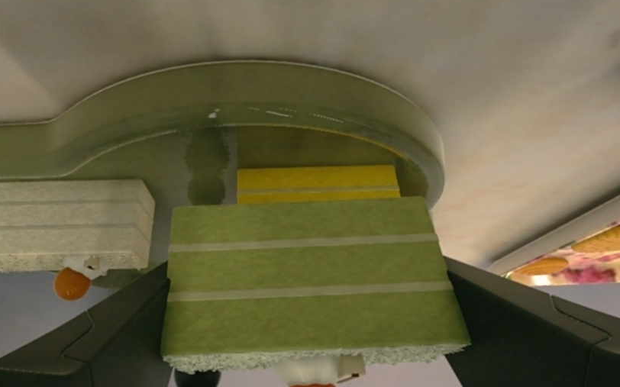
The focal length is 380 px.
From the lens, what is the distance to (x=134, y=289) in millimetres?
79

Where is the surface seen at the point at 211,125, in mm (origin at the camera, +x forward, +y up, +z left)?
(100, 19, 28)

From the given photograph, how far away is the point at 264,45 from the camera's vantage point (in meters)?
0.100

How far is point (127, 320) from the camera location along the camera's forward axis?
6.6 cm

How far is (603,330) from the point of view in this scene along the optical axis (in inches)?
2.69

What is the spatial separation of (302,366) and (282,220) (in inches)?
1.26

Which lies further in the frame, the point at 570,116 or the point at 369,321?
the point at 570,116

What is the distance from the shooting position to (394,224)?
0.099m

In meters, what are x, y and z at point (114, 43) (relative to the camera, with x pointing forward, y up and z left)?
(0.092, 0.040, 0.052)

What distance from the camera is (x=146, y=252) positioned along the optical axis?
0.163 metres

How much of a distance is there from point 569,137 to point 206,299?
156mm

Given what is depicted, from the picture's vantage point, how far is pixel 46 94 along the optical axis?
106mm

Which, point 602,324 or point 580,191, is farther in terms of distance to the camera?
point 580,191

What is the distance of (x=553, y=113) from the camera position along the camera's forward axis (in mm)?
149

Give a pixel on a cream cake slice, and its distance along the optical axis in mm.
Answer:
(67, 220), 143 mm

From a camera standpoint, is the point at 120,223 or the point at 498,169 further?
the point at 498,169

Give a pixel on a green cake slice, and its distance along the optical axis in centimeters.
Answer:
[366,270], 9.2 centimeters

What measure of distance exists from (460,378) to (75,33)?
12.2 centimetres

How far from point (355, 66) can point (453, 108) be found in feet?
0.147
